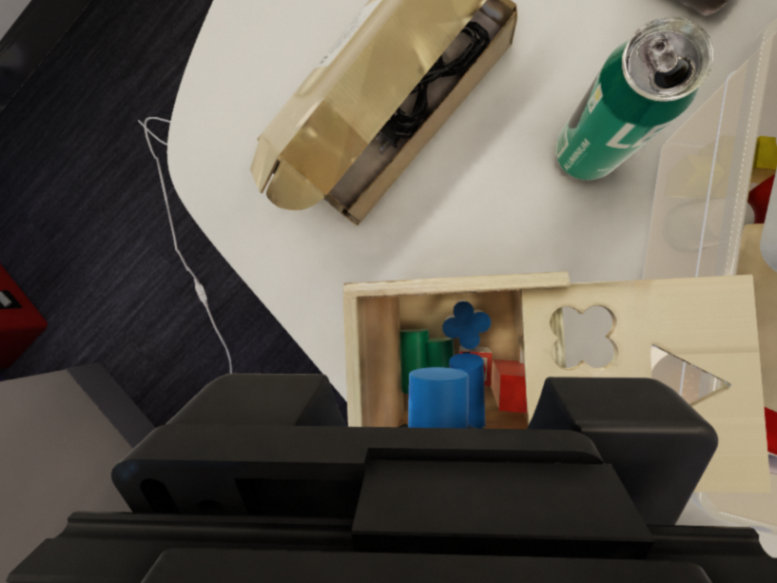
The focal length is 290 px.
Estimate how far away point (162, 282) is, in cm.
118.0
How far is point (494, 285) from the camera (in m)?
0.172
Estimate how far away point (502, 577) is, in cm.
2.4
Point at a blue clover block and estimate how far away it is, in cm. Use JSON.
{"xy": [463, 313], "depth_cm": 26.0}
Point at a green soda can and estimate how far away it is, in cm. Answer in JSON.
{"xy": [634, 99], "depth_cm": 19.1}
